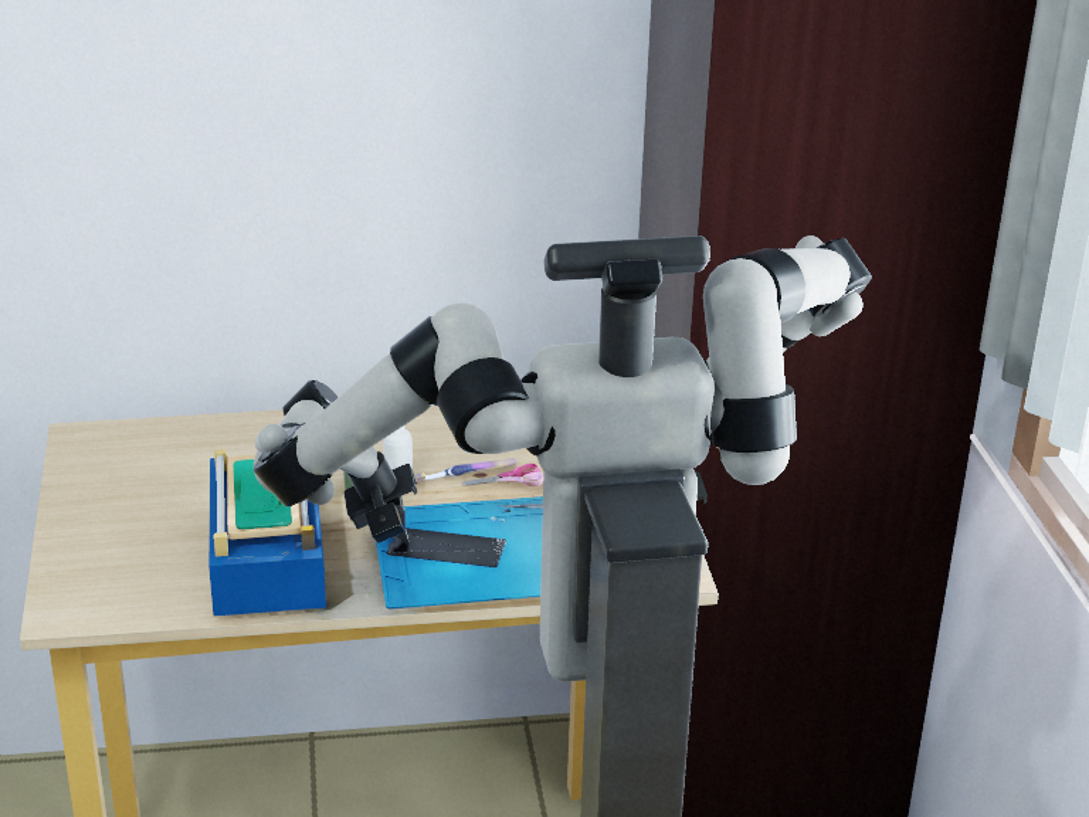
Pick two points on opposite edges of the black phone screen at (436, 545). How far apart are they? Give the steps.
Real span ≈ 15.7 cm
Opposite edges: (394, 541), (501, 553)
Span in the image = √((501 - 394)² + (553 - 541)²) = 108 px
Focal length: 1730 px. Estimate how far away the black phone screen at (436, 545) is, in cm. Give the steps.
Depth = focal length × real span / span in the image = 1730 × 15.7 / 108 = 251.5 cm
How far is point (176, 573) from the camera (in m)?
2.419
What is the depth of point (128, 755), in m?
3.028
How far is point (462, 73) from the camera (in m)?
2.792
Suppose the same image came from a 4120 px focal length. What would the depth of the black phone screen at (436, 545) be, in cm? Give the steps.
Depth = focal length × real span / span in the image = 4120 × 15.7 / 108 = 598.9 cm
